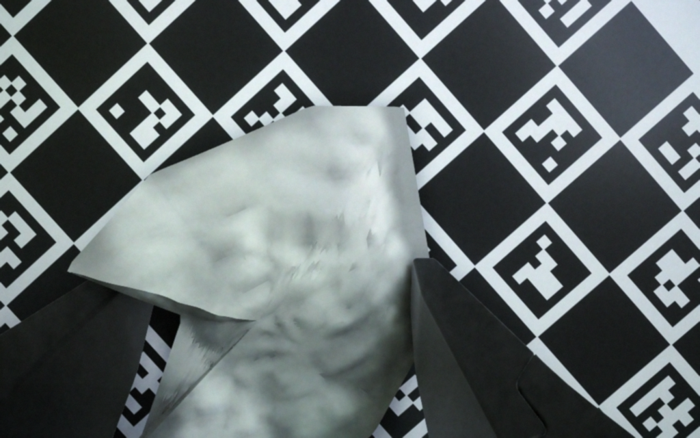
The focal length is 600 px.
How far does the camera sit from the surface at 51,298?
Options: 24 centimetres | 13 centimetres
13 centimetres

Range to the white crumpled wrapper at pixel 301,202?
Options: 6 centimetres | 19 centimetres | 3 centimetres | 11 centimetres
11 centimetres

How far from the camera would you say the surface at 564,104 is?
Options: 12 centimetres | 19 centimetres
12 centimetres

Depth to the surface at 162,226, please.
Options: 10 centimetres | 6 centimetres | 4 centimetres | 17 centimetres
10 centimetres

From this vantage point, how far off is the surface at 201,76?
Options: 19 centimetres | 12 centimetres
12 centimetres

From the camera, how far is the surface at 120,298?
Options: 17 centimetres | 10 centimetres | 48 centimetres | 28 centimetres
10 centimetres

